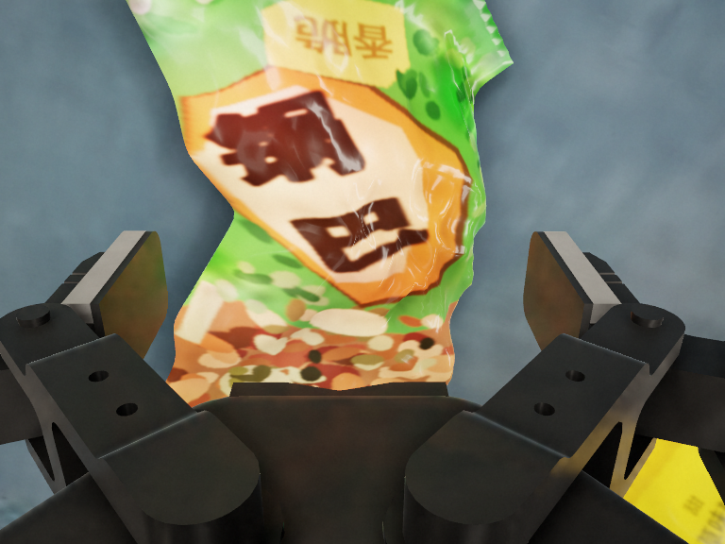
Operator: Tell me how far into the scene point (699, 55) sits, measured from the camera.
Robot: 18.8 centimetres
Operator: What depth would a depth sensor at the camera report for point (717, 106)?
Robot: 19.5 centimetres
Operator: From this vantage point, how far off is point (257, 39)?
Robot: 16.2 centimetres
